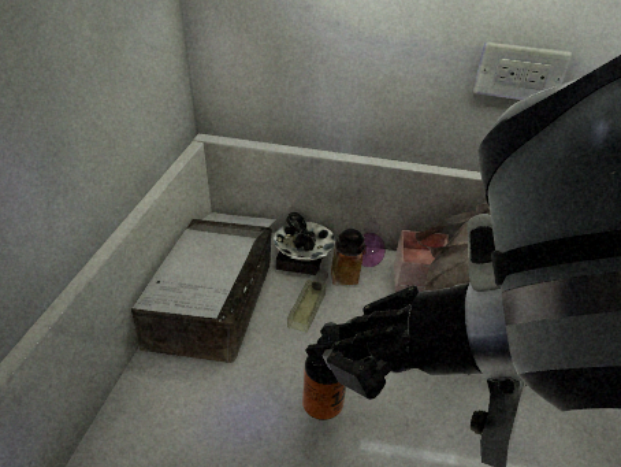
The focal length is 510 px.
What's the camera's distance to the dark box at (155, 329)?
Options: 36.8 cm | 63.0 cm
=> 63.0 cm
Estimate depth: the white printed paper at (189, 263).
Options: 69.3 cm | 180.9 cm | 112.0 cm | 292.2 cm
=> 69.3 cm
Could you check which is nearer to the camera, the surface at (322, 15) or the surface at (38, 8)?
Options: the surface at (322, 15) | the surface at (38, 8)
=> the surface at (38, 8)
